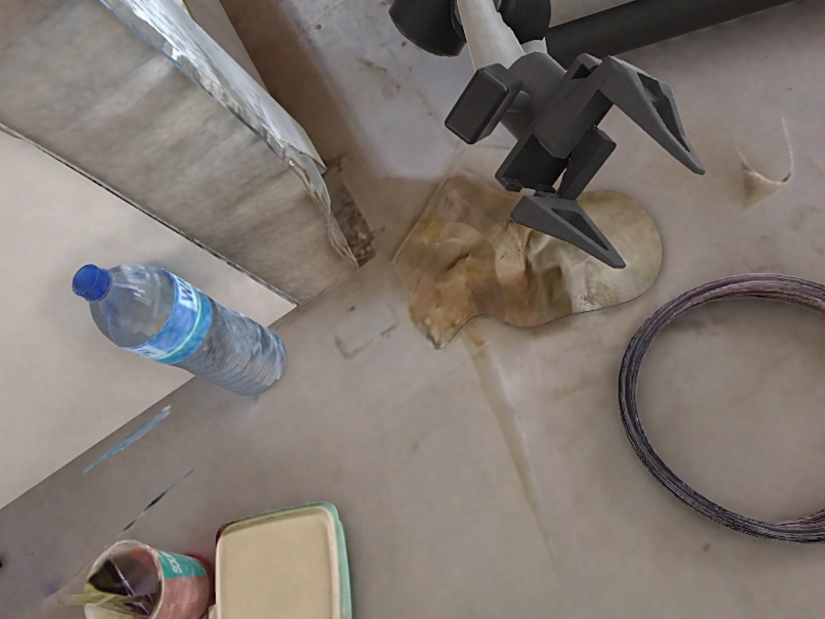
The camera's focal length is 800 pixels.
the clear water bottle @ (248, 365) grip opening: 8.6 centimetres.
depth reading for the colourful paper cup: 92.8 centimetres.
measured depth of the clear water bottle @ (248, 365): 96.0 centimetres.
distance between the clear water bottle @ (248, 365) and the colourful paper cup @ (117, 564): 27.1 centimetres.
